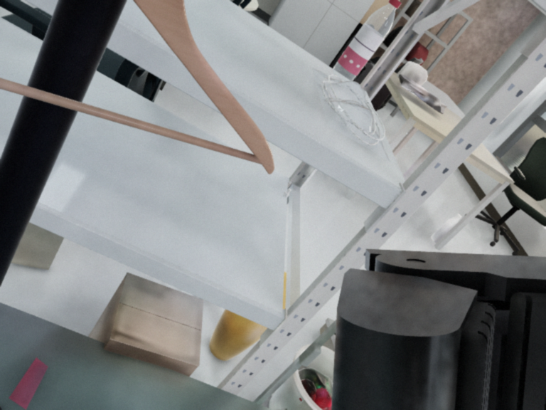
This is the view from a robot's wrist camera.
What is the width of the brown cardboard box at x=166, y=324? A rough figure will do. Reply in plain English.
Somewhere near 30 cm.
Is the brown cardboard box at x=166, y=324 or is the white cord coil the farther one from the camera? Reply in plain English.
I think the brown cardboard box.
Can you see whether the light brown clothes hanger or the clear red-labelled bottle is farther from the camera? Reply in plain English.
The clear red-labelled bottle sits farther back.
